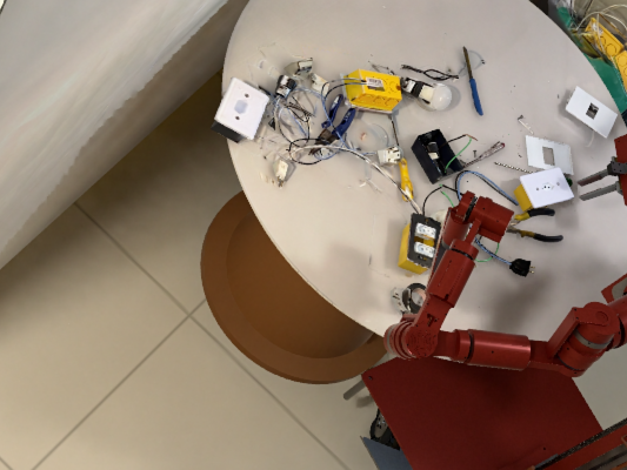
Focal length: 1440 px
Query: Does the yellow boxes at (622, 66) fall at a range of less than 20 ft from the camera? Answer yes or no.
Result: Yes.
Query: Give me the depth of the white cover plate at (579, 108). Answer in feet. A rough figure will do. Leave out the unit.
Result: 11
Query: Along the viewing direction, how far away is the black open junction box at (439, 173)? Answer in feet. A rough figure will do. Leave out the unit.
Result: 10
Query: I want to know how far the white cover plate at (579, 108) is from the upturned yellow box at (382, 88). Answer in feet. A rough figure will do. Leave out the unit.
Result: 2
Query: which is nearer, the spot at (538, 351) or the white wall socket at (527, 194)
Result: spot at (538, 351)
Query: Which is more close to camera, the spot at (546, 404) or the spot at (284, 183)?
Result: spot at (284, 183)
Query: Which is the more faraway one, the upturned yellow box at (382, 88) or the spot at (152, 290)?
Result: spot at (152, 290)
